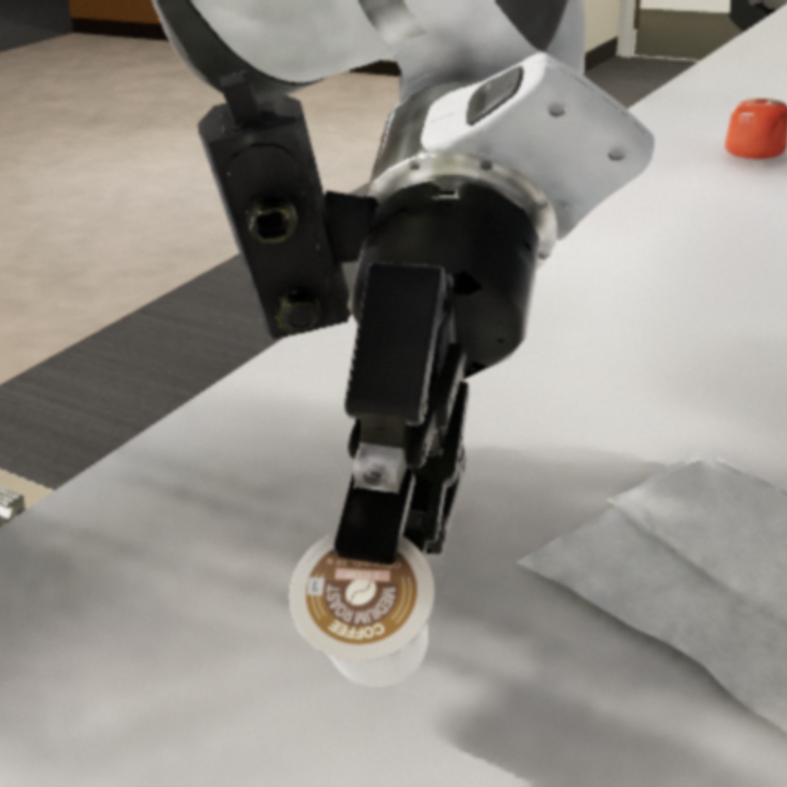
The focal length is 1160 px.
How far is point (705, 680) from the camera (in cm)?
46.0
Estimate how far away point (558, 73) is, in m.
0.451
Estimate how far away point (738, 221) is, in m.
0.918
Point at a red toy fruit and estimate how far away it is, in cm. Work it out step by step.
Location: (756, 133)
Opposite edges: (757, 98), (757, 159)
Size in the image = 159 - 98 = 61 px
Actual size ≈ 5.7 cm
Distance from the camera = focal length × actual size / size in the image = 1160 × 5.7 / 61 = 108.4 cm
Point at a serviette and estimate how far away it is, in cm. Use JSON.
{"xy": [767, 607], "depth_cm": 48.9}
